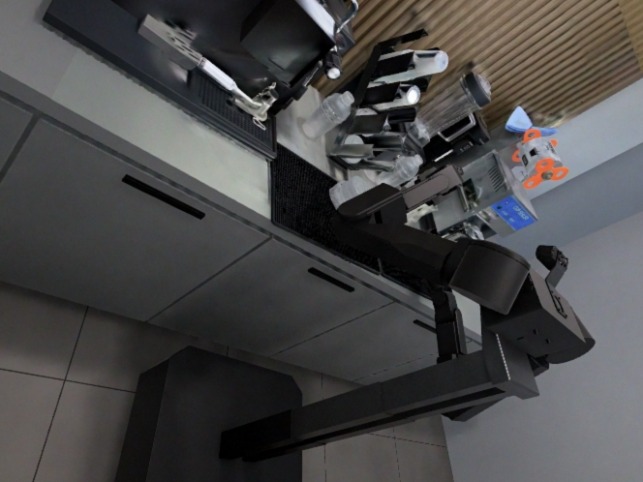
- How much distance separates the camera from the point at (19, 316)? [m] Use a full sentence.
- Along the camera's viewing axis, the point at (19, 316) is 1.38 meters out.
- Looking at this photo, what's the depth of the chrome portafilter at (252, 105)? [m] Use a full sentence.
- Along the camera's viewing axis, the chrome portafilter at (252, 105) is 1.14 meters out.
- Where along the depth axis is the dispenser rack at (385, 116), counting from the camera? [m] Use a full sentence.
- The photo places the dispenser rack at (385, 116) at a depth of 1.30 meters.
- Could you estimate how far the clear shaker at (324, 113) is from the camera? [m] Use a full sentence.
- The estimated depth of the clear shaker at (324, 113) from the camera is 1.33 meters.
